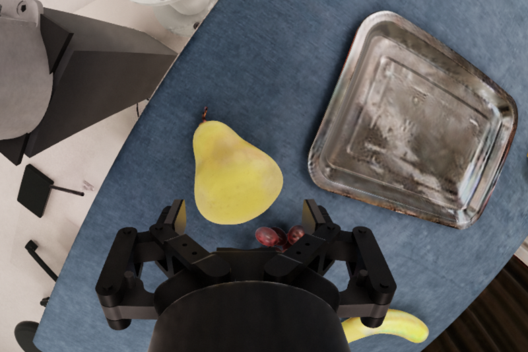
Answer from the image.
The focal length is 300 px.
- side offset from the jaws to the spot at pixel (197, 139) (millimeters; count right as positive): -39
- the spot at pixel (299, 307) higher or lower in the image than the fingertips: lower
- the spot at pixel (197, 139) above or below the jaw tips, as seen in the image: above
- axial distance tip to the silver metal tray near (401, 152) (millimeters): 81
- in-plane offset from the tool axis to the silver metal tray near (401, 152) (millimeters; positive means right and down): [+171, -17]
